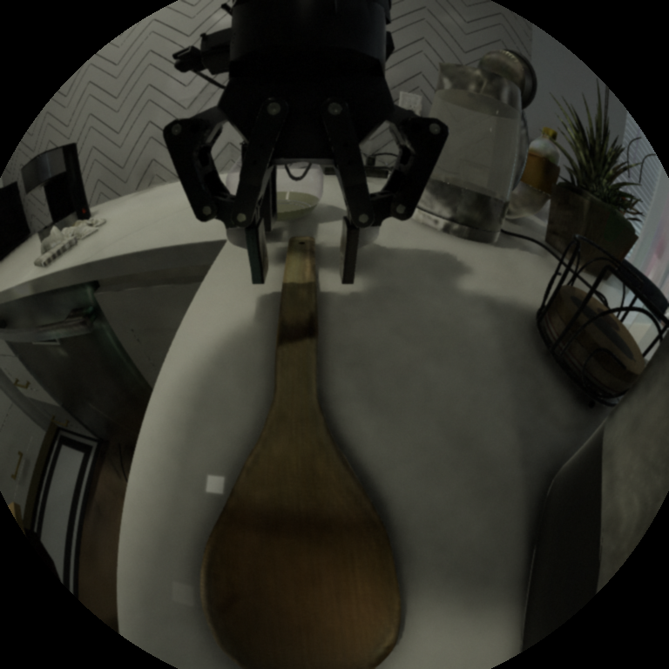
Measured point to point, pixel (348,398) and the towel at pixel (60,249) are 56 cm apart.
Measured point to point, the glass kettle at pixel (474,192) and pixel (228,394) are 33 cm apart.
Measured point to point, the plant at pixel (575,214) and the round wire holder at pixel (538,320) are 40 cm apart.
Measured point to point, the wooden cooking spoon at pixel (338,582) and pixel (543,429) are 13 cm apart.
